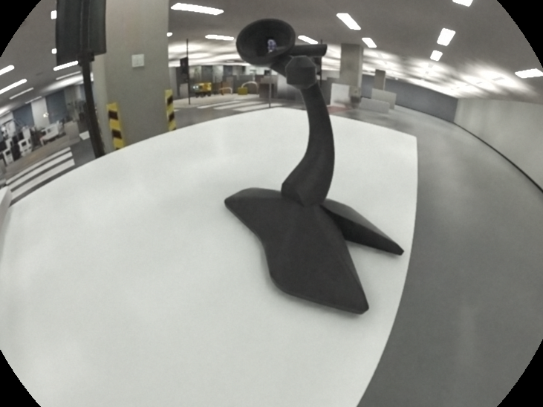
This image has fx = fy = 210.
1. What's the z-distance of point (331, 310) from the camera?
123 mm
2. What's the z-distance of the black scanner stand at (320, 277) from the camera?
128 mm
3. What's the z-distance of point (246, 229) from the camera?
192 mm
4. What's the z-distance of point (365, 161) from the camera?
349 mm
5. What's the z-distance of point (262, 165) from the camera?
313 mm
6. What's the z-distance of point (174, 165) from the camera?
318 mm
